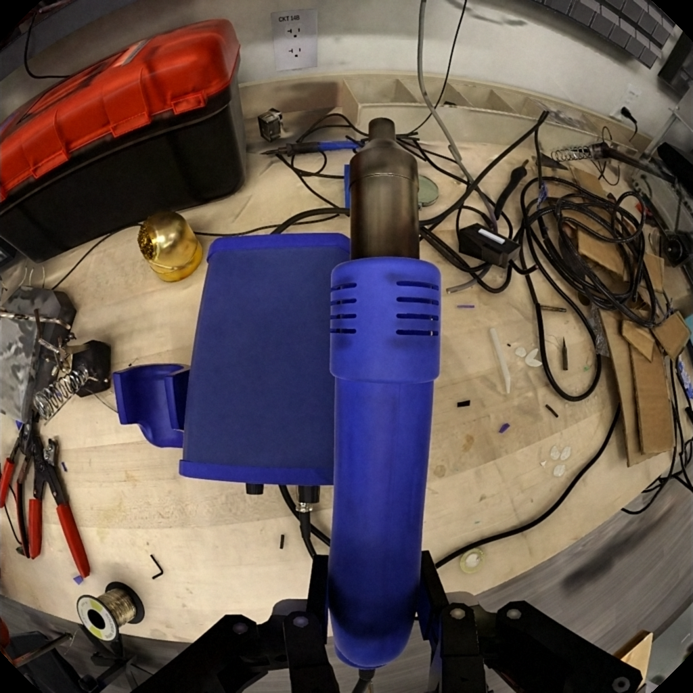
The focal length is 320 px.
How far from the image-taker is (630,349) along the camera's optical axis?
293mm

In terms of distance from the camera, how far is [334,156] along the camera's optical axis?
1.372 feet

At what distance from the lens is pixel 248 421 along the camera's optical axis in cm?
15.1

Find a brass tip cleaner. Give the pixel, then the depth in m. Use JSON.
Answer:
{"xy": [174, 237], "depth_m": 0.286}

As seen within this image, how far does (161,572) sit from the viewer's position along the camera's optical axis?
0.734 feet

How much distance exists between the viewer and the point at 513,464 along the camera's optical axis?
280 mm

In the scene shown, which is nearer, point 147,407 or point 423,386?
point 423,386

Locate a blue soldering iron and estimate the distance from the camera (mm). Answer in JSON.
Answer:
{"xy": [342, 145], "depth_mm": 412}

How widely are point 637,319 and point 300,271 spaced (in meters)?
0.413

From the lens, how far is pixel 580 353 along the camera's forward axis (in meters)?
0.326

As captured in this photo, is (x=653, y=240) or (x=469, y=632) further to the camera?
(x=653, y=240)

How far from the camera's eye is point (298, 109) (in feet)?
1.527

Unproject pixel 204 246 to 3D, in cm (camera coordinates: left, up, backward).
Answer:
(17.7, 12.5, -35.4)

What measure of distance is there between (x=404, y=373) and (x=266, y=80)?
1.890 feet

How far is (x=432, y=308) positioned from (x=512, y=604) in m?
0.105

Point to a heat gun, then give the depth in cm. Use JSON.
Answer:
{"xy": [372, 409], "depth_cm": 9.0}

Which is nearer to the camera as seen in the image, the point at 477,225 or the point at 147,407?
the point at 147,407

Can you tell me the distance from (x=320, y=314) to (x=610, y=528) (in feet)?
6.107

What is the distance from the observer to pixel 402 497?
3.62 inches

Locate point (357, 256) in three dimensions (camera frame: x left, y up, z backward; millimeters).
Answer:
(-4, 29, -98)
